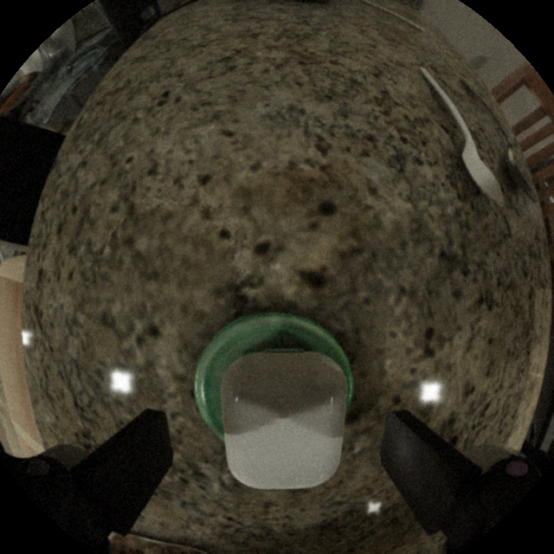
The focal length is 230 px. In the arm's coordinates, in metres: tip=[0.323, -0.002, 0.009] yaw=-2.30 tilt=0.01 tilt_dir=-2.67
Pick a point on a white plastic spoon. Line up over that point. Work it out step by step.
White plastic spoon: at (469, 159)
Where the gripper would land: (277, 424)
Gap right in the picture ≈ 0.147 m
Gap up in the picture ≈ 0.148 m
Picture right, in the arm's axes = (cos(yaw), sin(yaw)) = (cos(-2.30), sin(-2.30)) = (-0.666, -0.746)
Picture up, in the arm's axes = (-sin(yaw), cos(yaw)) = (0.746, -0.666)
Move = gap right × picture right + gap up × picture up = 0.147 × (-0.666, -0.746) + 0.148 × (0.746, -0.666) = (0.013, -0.208) m
New position = tip + move = (0.323, -0.002) + (0.013, -0.208) = (0.336, -0.210) m
Length of the move = √(0.013² + (-0.208)²) = 0.208 m
Lined up already (within 0.02 m)? 0.208 ≥ 0.02, so no
